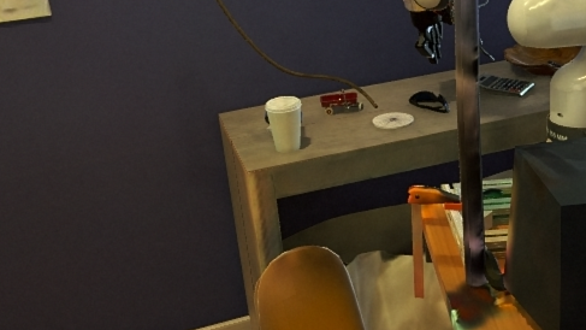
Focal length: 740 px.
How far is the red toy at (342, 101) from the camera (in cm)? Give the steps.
True size ≈ 9.6 cm
Opposite edges: (321, 104), (357, 99)
Apparent size = √((357 - 321)² + (104 - 99)²) = 36 px
Distance from the camera = focal length × true size / apparent size = 740 × 9.6 / 36 = 197.3 cm
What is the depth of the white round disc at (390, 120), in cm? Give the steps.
True size ≈ 10.3 cm
Opposite edges: (373, 120), (413, 120)
Apparent size = 413 - 373 = 40 px
Distance from the camera = focal length × true size / apparent size = 740 × 10.3 / 40 = 190.6 cm
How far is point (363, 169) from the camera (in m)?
1.75
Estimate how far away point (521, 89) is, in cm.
197.0
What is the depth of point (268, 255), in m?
1.75
